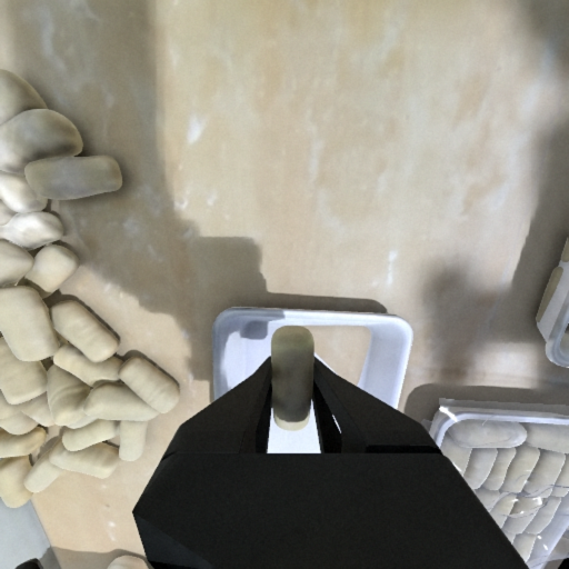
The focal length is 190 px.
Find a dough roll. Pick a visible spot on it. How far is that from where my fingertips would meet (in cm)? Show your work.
Where the fingertips would meet: at (291, 365), depth: about 12.5 cm
Dough roll: at (146, 379), depth: about 18.2 cm
Ahead = object depth - fingertip depth = 18.2 - 12.5 = 5.7 cm
Right of the fingertips: about -14.0 cm
Down from the fingertips: about 3.9 cm
Straight-line distance = sqrt(ahead^2 + right^2 + down^2) = sqrt(5.7^2 + (-14.0)^2 + 3.9^2) = 15.6 cm
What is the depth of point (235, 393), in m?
0.070
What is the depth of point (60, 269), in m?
0.156
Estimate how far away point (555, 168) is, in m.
0.147
